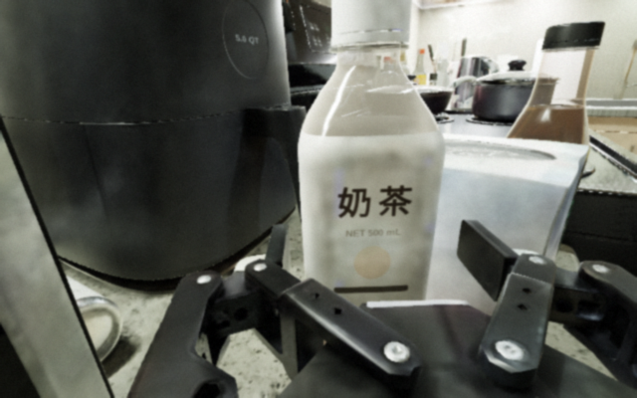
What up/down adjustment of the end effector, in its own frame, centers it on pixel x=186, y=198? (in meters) down 0.017 meters
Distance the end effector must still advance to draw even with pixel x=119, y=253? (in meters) 0.087 meters
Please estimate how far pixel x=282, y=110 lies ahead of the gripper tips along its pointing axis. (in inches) 5.4 inches
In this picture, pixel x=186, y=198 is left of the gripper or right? left
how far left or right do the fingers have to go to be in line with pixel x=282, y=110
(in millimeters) left 57 millimeters
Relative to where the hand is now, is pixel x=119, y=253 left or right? left
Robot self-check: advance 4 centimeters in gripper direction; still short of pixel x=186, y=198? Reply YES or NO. YES
